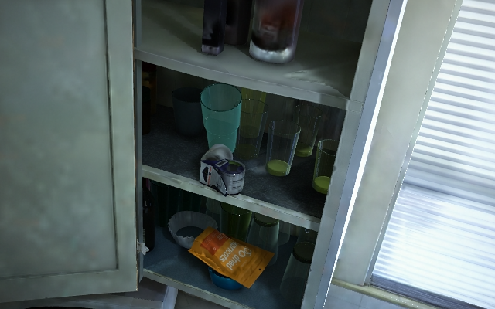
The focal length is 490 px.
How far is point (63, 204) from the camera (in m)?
1.028
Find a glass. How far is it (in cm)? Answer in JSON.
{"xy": [247, 146], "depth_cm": 112.6}
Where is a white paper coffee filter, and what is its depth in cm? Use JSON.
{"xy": [199, 218], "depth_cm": 138.1}
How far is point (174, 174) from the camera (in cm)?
106.2
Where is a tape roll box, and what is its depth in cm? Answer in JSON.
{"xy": [220, 180], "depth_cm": 99.5}
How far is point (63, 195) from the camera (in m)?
1.016
